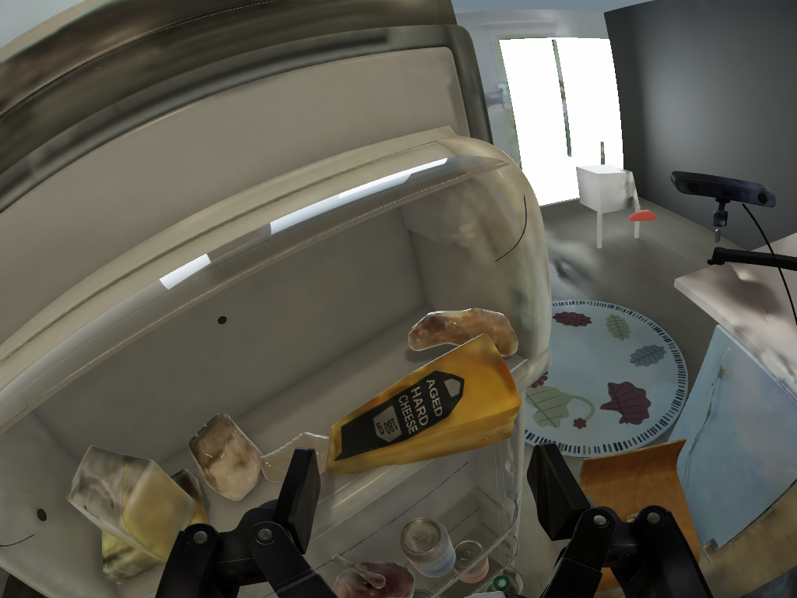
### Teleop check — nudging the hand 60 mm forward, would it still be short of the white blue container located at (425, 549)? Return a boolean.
True

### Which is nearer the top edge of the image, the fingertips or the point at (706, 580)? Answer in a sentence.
The fingertips are nearer the top of the image than the point at (706, 580).

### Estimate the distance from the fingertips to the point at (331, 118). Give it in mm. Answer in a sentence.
I'd put it at 173 mm.

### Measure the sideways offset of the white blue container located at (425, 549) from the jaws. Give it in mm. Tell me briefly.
About 22 mm to the right, I think.

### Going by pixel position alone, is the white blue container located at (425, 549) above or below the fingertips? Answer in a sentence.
In the picture, the white blue container located at (425, 549) is below the fingertips.

